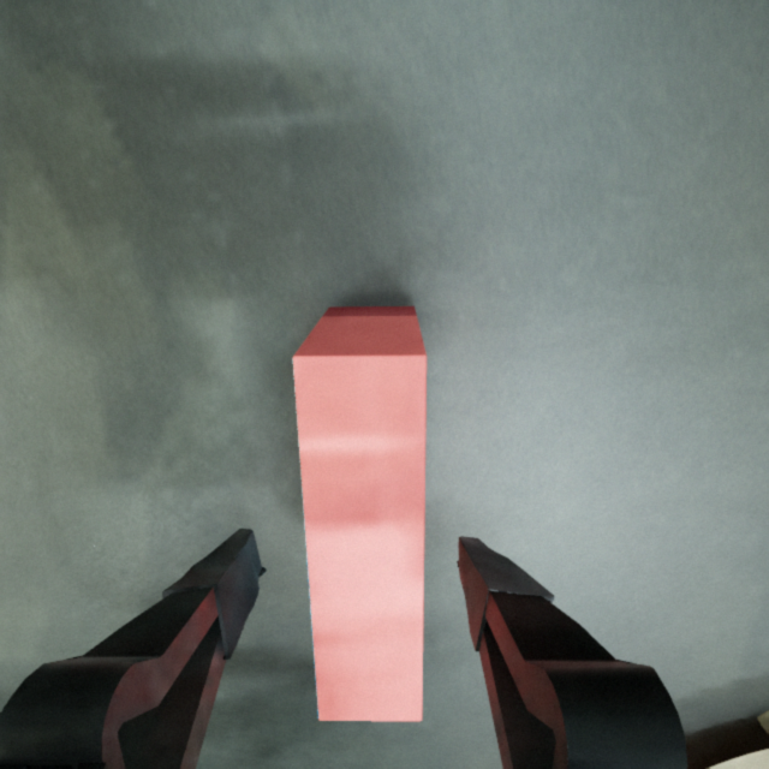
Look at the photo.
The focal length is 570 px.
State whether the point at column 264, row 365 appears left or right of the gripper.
Left
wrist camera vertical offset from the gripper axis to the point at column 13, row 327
Up: 5.3 cm
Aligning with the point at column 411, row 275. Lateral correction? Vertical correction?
Right: 1.7 cm / up: 7.2 cm
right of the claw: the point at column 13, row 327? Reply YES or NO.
NO
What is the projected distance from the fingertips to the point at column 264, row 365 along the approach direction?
6.5 cm
